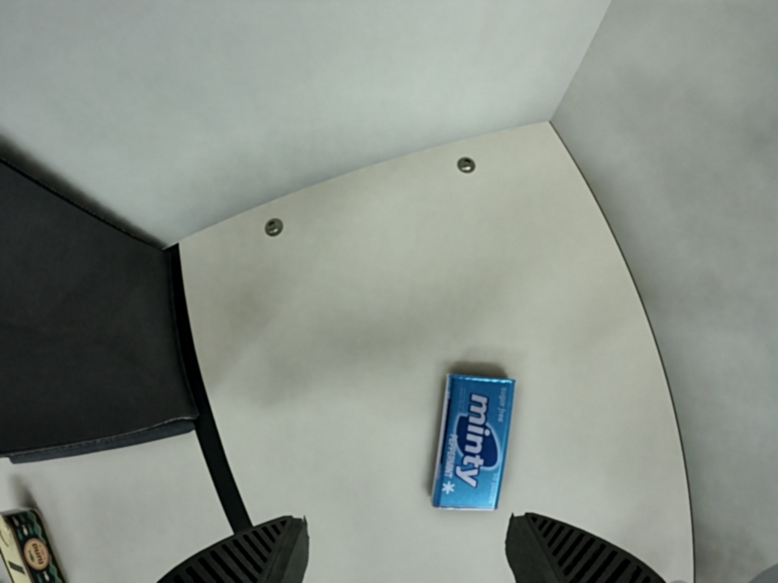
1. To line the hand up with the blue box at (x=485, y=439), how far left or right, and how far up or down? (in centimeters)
4.6 cm right / 0.8 cm up
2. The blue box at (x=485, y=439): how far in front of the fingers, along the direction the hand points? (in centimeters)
6.9 cm
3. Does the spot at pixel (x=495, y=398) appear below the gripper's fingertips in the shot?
no
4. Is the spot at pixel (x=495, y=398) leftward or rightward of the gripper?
right
